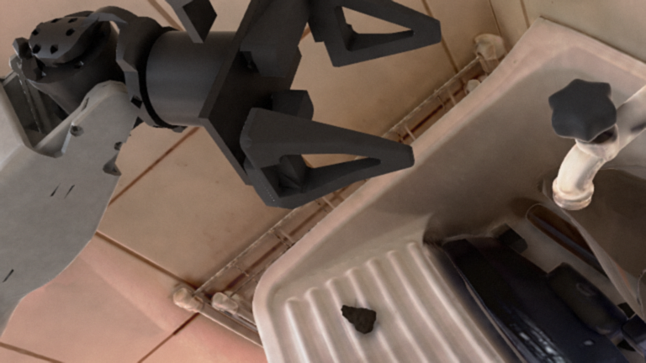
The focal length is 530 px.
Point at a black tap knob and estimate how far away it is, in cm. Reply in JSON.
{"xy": [595, 107], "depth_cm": 23.5}
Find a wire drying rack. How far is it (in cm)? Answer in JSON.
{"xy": [198, 306], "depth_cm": 67.7}
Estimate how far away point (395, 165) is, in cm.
25.8
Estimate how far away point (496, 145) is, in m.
0.585
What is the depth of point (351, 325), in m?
0.522
